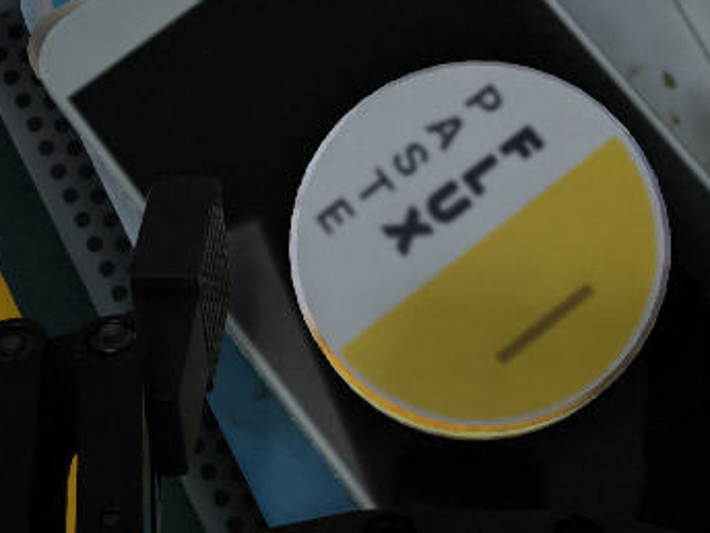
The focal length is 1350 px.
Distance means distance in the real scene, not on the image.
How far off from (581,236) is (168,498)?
0.328ft

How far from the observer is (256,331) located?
188 millimetres

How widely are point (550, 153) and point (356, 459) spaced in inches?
1.93

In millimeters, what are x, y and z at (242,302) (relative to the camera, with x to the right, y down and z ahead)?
(-16, 5, 189)

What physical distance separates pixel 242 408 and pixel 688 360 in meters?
0.07

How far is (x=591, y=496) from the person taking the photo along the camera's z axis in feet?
0.59

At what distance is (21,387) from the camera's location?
0.445ft

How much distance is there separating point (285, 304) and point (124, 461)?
0.06 m

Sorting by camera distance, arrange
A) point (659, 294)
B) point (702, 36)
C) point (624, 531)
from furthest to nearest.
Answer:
1. point (702, 36)
2. point (659, 294)
3. point (624, 531)

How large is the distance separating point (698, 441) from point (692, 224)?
0.099 ft

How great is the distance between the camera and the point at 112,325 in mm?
142

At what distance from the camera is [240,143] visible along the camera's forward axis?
193mm

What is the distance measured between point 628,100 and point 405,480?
62 mm

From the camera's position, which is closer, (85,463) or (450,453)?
(85,463)

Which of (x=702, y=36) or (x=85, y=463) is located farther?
(x=702, y=36)

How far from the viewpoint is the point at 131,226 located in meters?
0.21

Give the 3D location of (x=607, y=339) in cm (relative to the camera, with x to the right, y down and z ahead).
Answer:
(3.2, 0.9, 16.8)

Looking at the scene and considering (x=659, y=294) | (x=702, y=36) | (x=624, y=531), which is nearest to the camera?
(x=624, y=531)

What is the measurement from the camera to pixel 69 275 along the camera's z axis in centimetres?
24.5

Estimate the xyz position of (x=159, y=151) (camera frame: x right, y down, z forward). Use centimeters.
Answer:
(-2.8, -1.6, 19.4)

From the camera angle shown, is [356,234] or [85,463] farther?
[356,234]

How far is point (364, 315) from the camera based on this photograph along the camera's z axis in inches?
6.72

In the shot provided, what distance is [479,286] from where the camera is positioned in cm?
17.0
